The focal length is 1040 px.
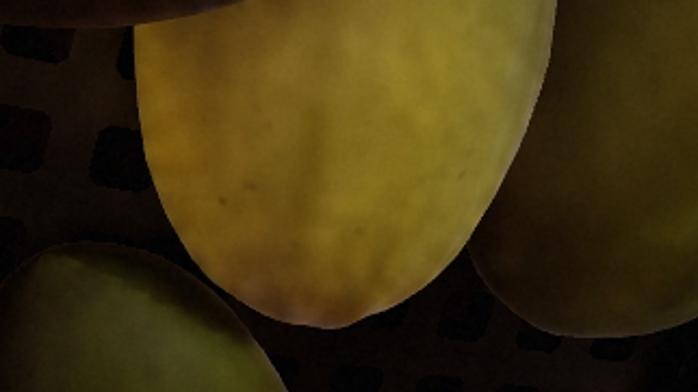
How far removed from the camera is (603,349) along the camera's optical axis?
0.770 feet

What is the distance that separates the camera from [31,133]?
176 mm

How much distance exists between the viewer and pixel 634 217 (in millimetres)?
156

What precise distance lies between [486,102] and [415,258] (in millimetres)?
24

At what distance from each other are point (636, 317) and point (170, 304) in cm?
7.3

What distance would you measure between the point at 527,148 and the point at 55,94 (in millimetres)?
76

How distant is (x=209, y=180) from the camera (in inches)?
5.38

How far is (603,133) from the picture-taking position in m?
0.154

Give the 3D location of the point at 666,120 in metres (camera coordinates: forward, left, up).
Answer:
(0.150, -0.045, 0.011)

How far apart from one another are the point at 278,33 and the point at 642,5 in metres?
0.057

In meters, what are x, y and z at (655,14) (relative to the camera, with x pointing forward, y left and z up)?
(0.149, -0.043, 0.026)

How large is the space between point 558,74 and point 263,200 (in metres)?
0.051

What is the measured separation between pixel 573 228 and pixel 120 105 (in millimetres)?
75

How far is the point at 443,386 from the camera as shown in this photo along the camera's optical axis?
0.226 meters

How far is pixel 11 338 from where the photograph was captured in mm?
148

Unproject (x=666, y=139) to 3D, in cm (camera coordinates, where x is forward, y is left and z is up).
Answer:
(15.1, -4.5, 0.8)

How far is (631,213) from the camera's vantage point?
156 mm

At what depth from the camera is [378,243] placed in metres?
0.136
